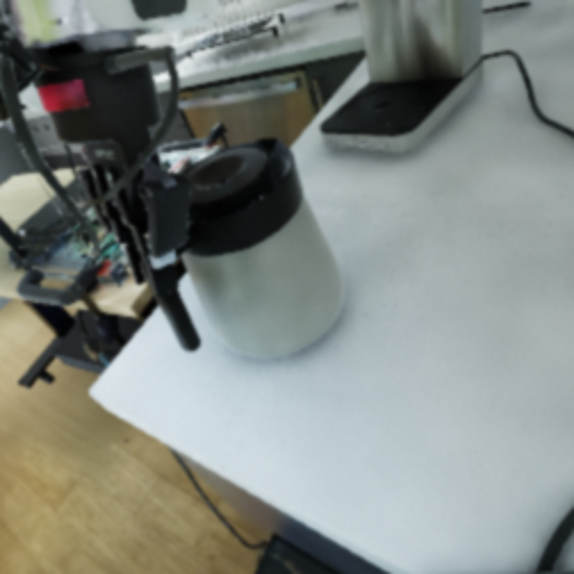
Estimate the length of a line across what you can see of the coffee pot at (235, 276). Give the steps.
True span: about 12.9 cm
Opposite edges: (191, 278), (318, 225)
Span in the image = sqrt((318 - 191)^2 + (278 - 225)^2) = 138 px
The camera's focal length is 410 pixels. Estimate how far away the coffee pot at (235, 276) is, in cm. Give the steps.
Distance from the camera = focal length * true span / span in the image = 410 * 12.9 / 138 = 38.3 cm
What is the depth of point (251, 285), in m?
0.355
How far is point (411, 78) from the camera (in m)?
0.690
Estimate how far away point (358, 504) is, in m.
0.297
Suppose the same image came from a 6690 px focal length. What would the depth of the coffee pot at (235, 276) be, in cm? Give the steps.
Distance from the camera = focal length * true span / span in the image = 6690 * 12.9 / 138 = 625.4 cm
